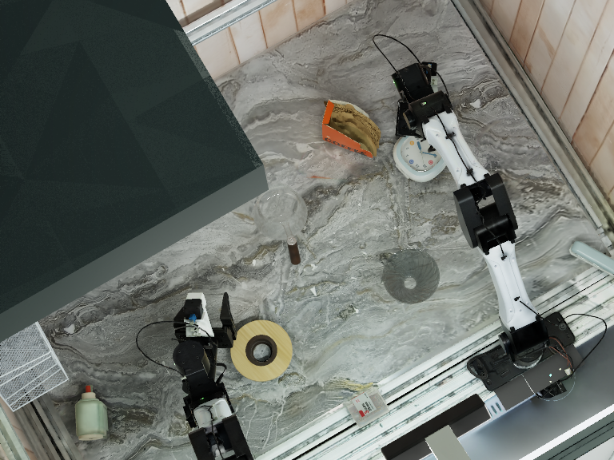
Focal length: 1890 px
> I'd like the distance from the camera to the clear plastic box at <368, 402>. [m]
Somewhere near 3.65 metres.
> how about the white wire basket at <21, 335>, is it farther than 2 metres from the camera
(yes/no)
Yes
> Please determine how far apart the white wire basket at <21, 335> and the wooden ring dripper stand at <278, 359> are. [m]
Roughly 0.52 metres.
> Please give distance of the clear plastic box at <368, 402> from point <336, 321>. [m]
Approximately 0.17 metres.
> Say the depth of the pale blue stapler at <584, 251>. [m]
Roughly 3.68 metres from the viewpoint.
> Distance of the ribbed dripper at <411, 266> from the lens in m?
It's 3.68 metres away.
> How much distance separates the camera from the wooden ring dripper stand at <278, 359> in m?
3.66 metres from the camera.
> how about point <464, 73>, is it farther than 3 metres from the camera
(yes/no)
Yes
